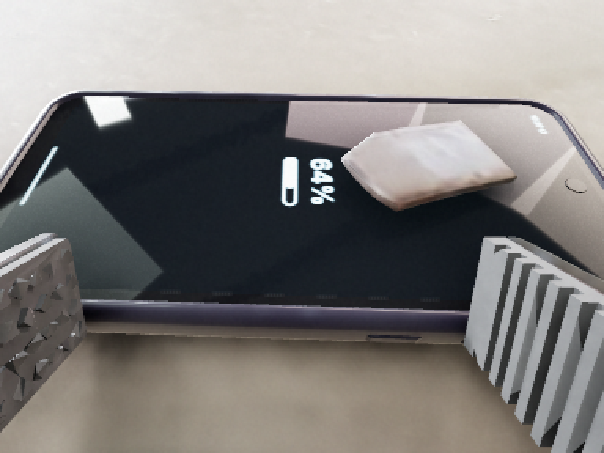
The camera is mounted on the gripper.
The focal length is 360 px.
depth of the small flat scrap at <422, 161>: 0.094 m
farther target (pixel <362, 197>, pixel <79, 386>): pixel <362, 197>
est. distance pixel <258, 438> to the small flat scrap at <422, 161>: 0.075 m
distance camera to pixel <104, 298>: 0.076 m
